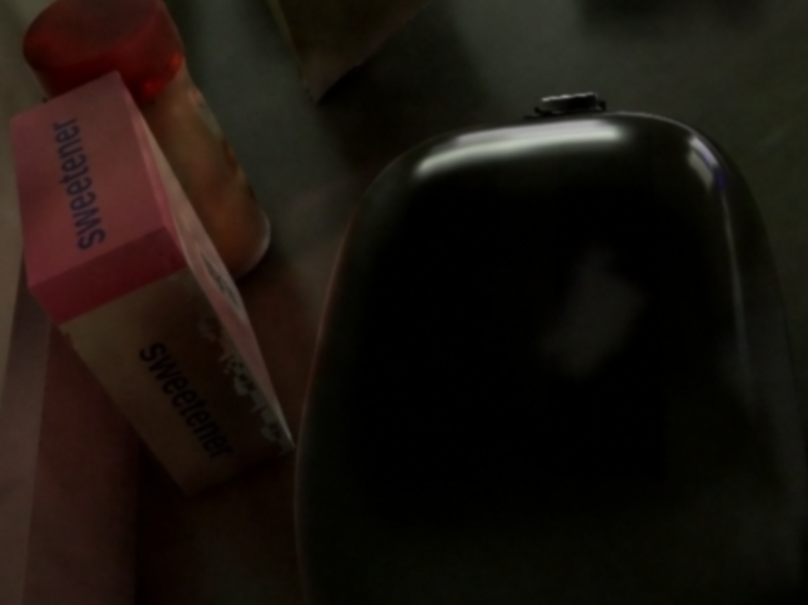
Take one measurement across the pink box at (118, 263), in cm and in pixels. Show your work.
True span ≈ 19.9 cm
Edges: (34, 108), (235, 476)
Span in the image = sqrt((235 - 34)^2 + (476 - 108)^2) = 419 px
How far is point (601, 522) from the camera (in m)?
0.29
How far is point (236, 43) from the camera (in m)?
0.79
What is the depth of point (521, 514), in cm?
29.4
